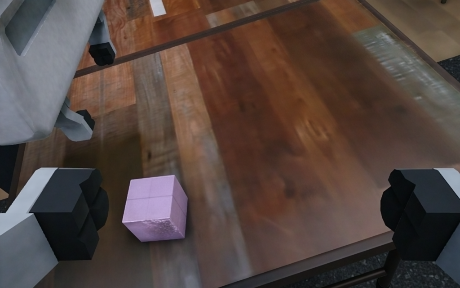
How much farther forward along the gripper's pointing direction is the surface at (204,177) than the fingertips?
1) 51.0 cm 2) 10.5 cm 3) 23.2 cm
3
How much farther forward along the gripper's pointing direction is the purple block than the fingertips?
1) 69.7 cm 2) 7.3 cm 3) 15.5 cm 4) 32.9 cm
3
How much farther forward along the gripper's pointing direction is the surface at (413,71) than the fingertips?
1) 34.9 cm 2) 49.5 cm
1
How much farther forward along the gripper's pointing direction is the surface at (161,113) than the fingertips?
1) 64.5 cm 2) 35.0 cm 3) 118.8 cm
2
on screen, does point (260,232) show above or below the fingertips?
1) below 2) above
1
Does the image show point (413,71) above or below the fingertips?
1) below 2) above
2
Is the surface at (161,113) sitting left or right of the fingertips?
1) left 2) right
1
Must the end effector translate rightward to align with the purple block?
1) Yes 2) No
2
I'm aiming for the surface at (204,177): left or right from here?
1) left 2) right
1
